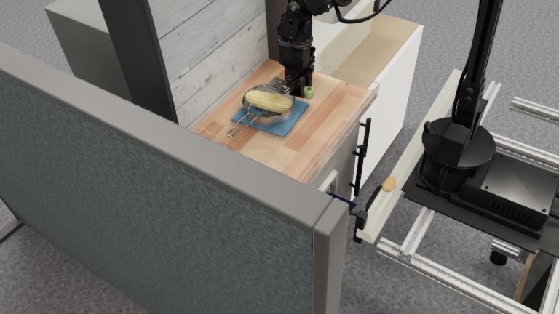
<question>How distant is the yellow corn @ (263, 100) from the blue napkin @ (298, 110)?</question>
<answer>7.4cm</answer>
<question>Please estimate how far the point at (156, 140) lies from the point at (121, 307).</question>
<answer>84.5cm</answer>
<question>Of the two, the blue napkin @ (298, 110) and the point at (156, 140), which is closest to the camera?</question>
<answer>The point at (156, 140)</answer>
